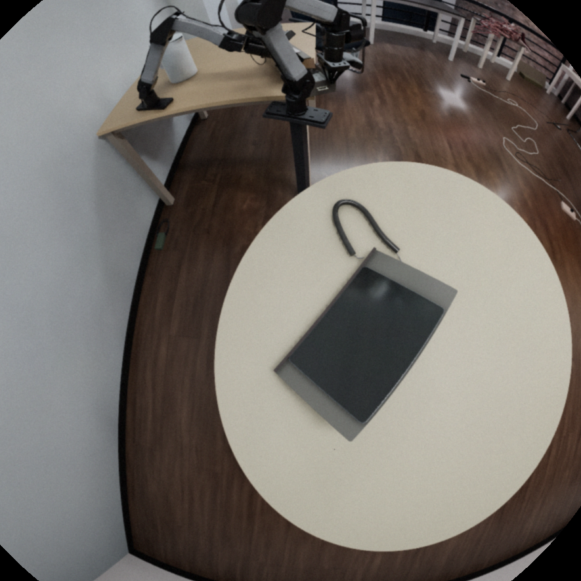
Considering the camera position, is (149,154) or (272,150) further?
(272,150)

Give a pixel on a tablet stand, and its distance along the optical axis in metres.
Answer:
(299, 379), 0.457 metres

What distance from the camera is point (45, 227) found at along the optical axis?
673mm

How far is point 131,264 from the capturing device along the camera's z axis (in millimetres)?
1292

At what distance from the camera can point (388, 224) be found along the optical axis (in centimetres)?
56.2

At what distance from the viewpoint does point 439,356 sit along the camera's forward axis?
18.77 inches

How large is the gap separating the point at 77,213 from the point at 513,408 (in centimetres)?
169.1

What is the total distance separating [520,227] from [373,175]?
0.487 m

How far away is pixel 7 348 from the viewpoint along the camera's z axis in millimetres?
501

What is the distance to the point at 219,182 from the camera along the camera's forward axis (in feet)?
5.071

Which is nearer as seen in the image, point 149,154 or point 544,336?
point 544,336

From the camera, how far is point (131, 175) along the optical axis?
3.854ft

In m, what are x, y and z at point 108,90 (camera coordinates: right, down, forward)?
(-0.915, -1.046, 0.796)

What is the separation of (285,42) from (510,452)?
114.7cm

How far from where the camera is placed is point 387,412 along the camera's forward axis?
0.458 meters

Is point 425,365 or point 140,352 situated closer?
point 425,365

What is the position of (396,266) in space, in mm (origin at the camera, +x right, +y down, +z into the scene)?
(215, -48, 489)

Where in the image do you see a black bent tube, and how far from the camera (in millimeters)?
(338, 203), 570 millimeters

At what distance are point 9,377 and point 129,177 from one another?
118.6cm
